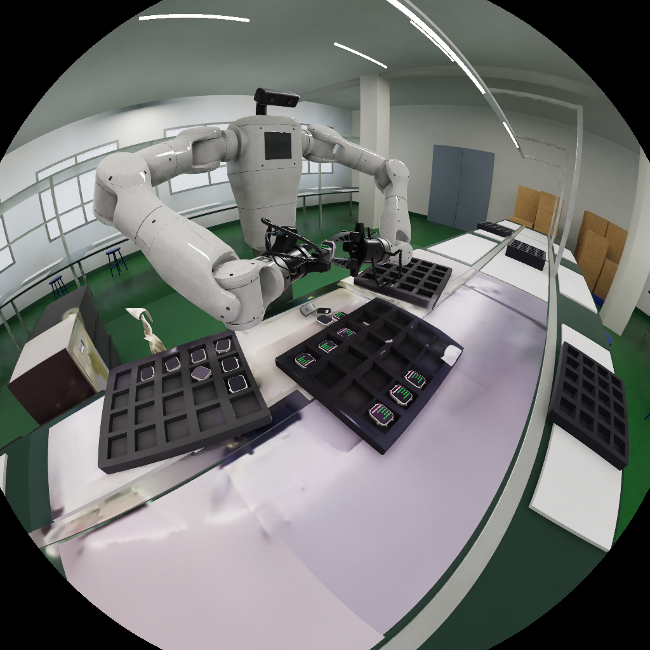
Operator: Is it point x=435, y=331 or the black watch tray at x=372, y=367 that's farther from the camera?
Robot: point x=435, y=331
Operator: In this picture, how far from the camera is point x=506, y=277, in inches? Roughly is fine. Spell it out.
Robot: forty-three inches
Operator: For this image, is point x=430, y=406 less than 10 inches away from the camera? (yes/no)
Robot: no
